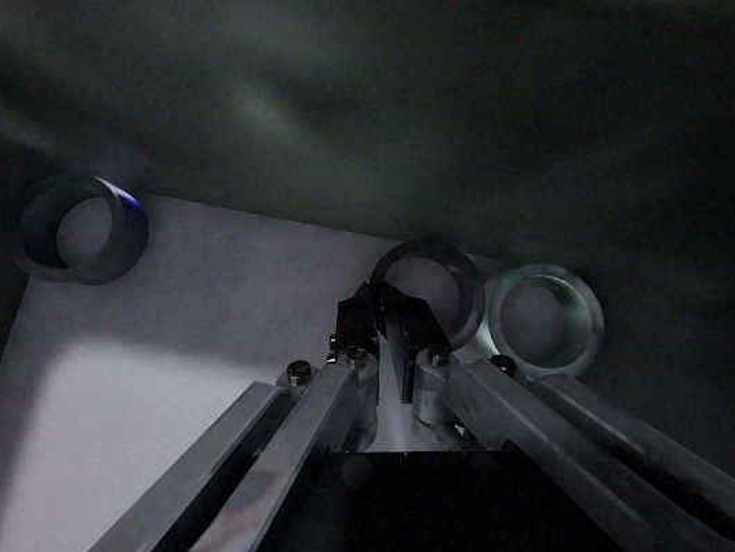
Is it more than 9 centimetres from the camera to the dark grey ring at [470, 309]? yes
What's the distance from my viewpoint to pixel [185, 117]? 7.6 centimetres
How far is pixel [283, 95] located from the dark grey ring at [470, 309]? 10.6 centimetres
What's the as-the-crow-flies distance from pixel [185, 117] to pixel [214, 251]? 7.4 centimetres
